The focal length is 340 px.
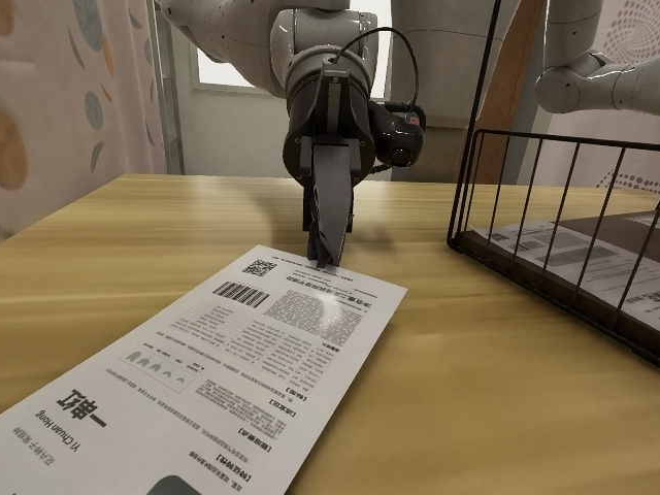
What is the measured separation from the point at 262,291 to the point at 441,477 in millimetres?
124

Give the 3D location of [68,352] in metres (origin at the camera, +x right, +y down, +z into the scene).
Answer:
(-0.129, 0.052, 0.172)

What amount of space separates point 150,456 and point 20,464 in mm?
43

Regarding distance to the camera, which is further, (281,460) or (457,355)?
(457,355)

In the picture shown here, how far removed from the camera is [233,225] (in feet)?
1.152

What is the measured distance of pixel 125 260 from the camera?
0.265 meters

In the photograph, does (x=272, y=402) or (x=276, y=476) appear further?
(x=272, y=402)

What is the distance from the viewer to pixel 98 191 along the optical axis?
42.8cm

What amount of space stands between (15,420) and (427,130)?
62.6cm

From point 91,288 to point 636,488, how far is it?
0.295 m

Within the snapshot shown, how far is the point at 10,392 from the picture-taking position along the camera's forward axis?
0.148 meters

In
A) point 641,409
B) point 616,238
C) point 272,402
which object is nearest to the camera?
point 272,402

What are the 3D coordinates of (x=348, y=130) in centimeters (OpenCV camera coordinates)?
(1.3, -8.1, 23.8)

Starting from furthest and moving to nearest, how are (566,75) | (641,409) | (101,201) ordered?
(566,75) > (101,201) > (641,409)

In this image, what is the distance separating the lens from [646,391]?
17.2 centimetres

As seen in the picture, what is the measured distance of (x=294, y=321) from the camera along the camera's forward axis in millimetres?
176

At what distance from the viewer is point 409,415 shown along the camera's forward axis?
5.90 inches

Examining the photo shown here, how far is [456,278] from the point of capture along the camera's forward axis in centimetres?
27.4

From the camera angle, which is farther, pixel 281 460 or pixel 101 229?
pixel 101 229

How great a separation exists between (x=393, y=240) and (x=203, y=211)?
0.211 meters

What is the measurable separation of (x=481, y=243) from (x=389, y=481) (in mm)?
229

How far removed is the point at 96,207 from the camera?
1.218 ft

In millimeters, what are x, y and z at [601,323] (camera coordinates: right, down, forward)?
(183, 51, 227)
